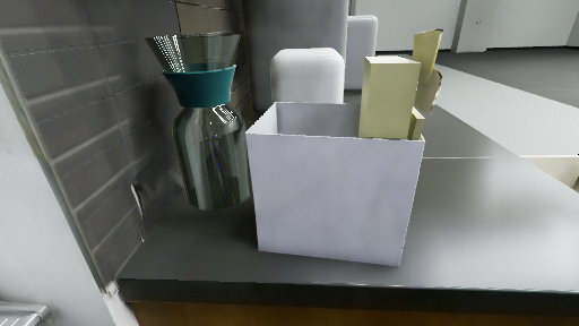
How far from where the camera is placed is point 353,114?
360 millimetres

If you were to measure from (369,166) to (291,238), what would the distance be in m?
0.123

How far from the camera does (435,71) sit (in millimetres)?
203

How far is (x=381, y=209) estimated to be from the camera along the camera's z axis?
277 millimetres

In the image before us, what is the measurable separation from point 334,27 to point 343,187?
56.7cm

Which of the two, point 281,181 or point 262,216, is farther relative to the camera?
point 262,216

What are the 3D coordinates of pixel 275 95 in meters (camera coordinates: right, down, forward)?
(-0.029, -0.138, 0.572)

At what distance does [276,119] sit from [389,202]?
0.188 meters

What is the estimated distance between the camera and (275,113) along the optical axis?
1.232 feet

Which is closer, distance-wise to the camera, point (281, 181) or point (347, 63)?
point (281, 181)

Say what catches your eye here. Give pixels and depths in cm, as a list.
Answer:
- white open-topped box (294,165): 27.4 cm
- glass coffee jug (193,71): 32.6 cm

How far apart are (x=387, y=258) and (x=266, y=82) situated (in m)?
0.598

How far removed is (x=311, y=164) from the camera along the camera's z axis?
0.885ft

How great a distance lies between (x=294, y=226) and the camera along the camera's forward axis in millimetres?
308

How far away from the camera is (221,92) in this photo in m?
0.358

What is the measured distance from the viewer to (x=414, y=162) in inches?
9.76

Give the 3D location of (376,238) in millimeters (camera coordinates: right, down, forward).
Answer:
(91, 79, 293)

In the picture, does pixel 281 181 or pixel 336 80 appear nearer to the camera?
pixel 281 181
